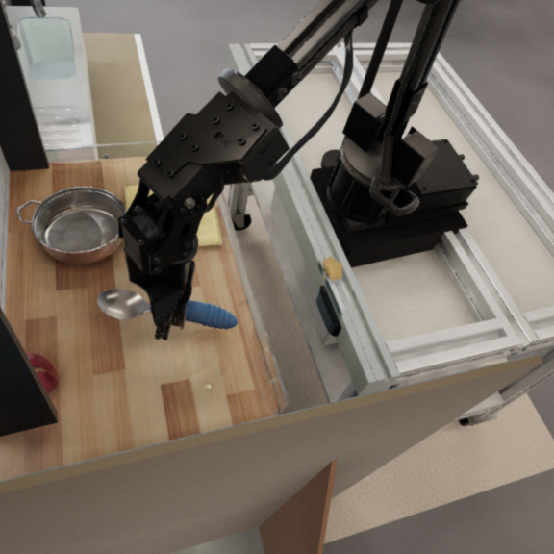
point (x=438, y=547) → the silver metal pot at (x=86, y=222) length:
0.851 metres
the spoon at (x=115, y=306) → the open drawer at (x=153, y=110) length:
0.485 metres
point (x=473, y=223) → point (x=388, y=332) length:
0.268 metres
point (x=520, y=457) → point (x=150, y=229) length:
1.026 metres
point (x=175, y=32) → point (x=167, y=59) length:
0.182 metres
